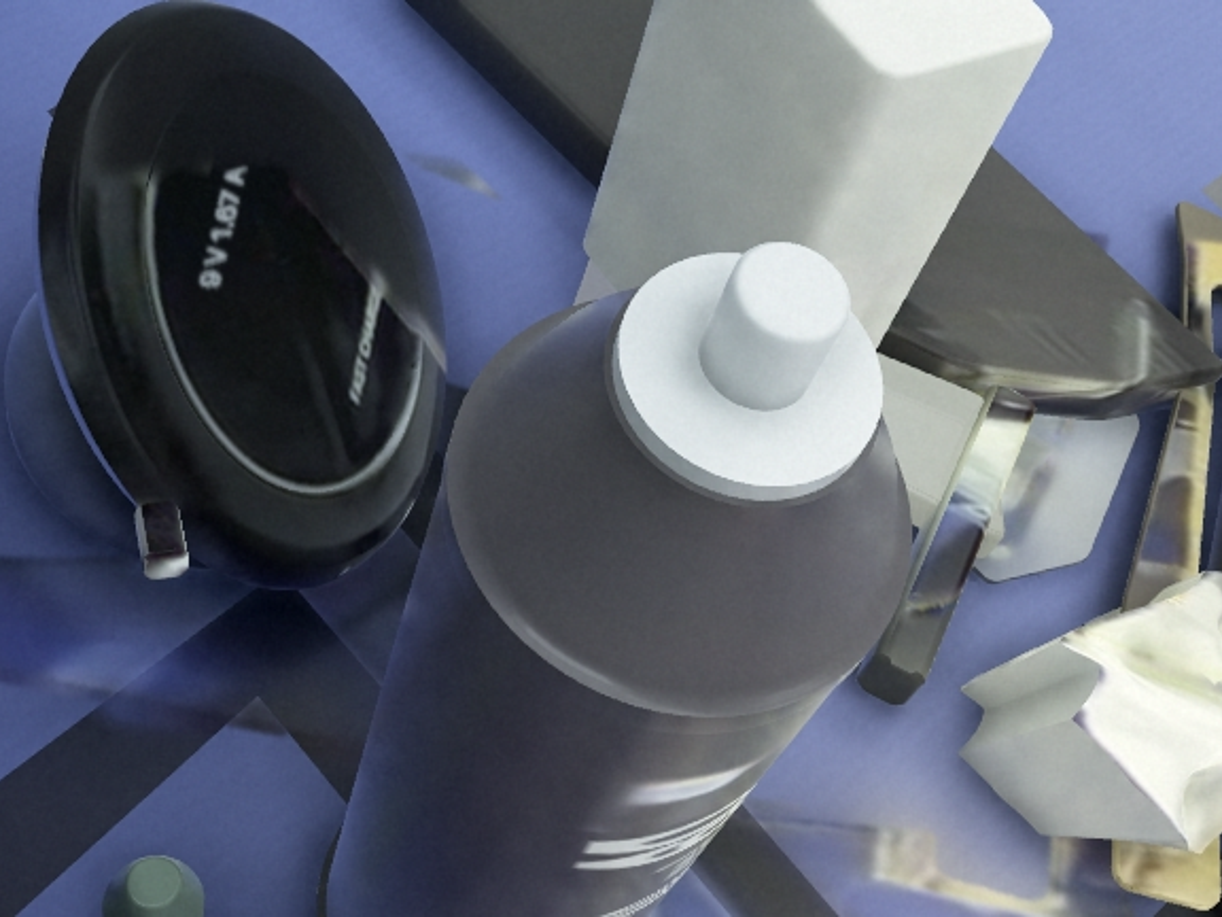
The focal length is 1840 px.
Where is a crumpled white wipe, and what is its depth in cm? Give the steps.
Position in the image: (1170, 758)
Edges: (1085, 622), (1184, 850)
Size in pixels = √((1184 - 1085)² + (850 - 622)²) = 249 px
Physical size ≈ 5.0 cm
Depth = focal length × physical size / size in pixels = 1840 × 5.0 / 249 = 36.9 cm
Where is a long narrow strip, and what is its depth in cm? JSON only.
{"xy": [1182, 465], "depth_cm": 42.3}
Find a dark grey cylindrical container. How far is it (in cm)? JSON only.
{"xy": [618, 648], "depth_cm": 19.3}
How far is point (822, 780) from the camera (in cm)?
37.4
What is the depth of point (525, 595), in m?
0.195
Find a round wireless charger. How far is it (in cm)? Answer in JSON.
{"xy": [270, 342], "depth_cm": 33.5}
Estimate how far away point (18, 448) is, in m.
0.357
